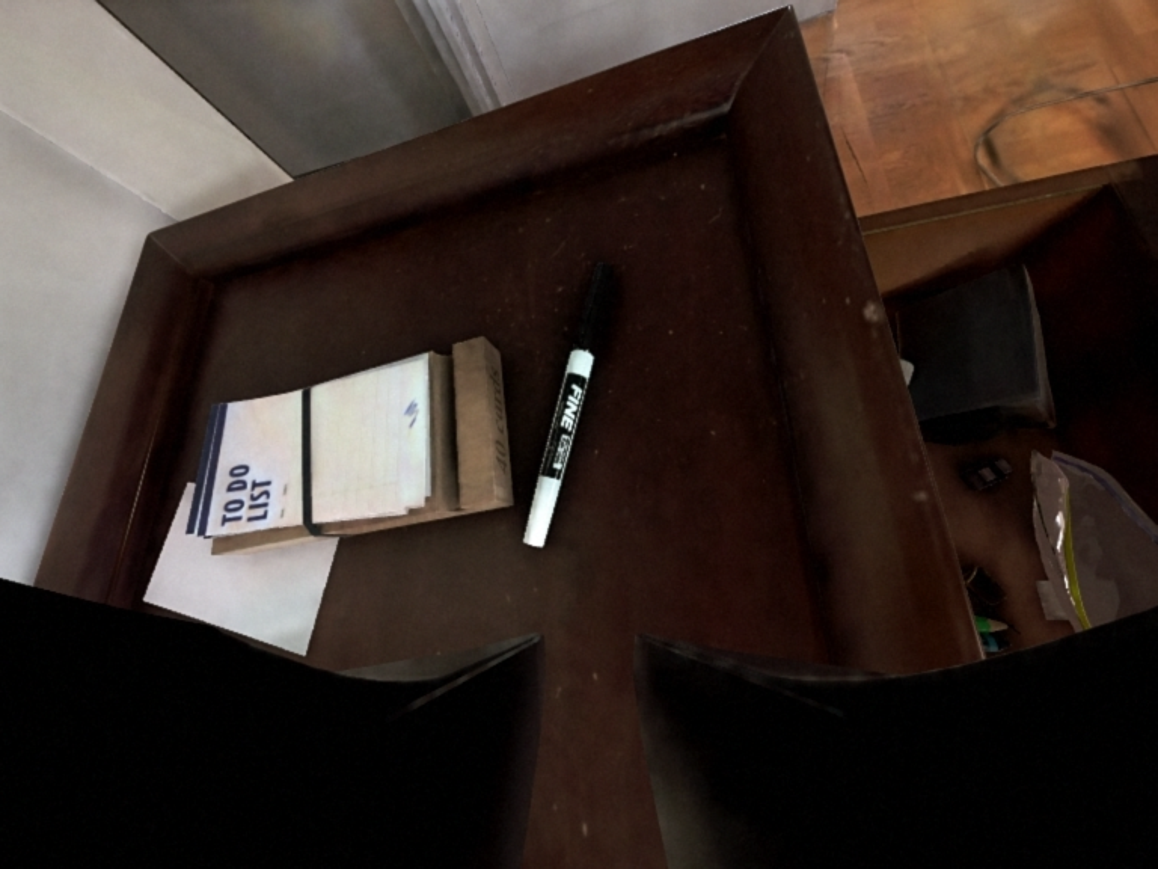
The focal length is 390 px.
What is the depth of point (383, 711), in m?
0.022
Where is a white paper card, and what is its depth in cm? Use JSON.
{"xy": [267, 613], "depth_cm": 20.3}
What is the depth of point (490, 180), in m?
0.224
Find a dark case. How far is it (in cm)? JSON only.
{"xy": [1001, 379], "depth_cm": 20.4}
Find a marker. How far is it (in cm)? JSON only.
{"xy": [539, 503], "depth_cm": 16.9}
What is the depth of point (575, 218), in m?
0.216
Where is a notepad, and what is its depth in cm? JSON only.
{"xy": [386, 439], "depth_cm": 18.3}
